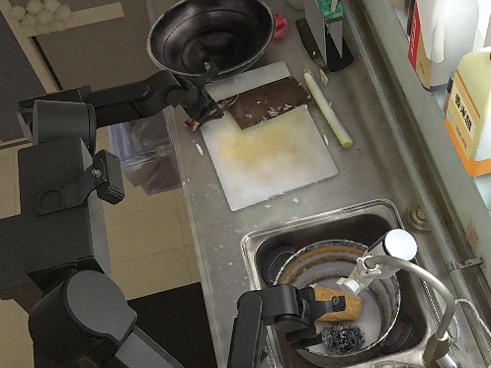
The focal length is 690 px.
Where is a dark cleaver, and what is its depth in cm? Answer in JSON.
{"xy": [271, 95], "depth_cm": 183.8}
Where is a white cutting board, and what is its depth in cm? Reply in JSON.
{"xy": [252, 167], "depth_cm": 172.5}
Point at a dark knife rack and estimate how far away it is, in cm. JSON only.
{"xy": [311, 39], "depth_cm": 194.0}
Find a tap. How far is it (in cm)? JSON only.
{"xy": [398, 257], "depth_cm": 119.8}
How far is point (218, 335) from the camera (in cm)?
150.1
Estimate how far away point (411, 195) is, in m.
1.67
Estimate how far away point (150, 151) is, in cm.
187.3
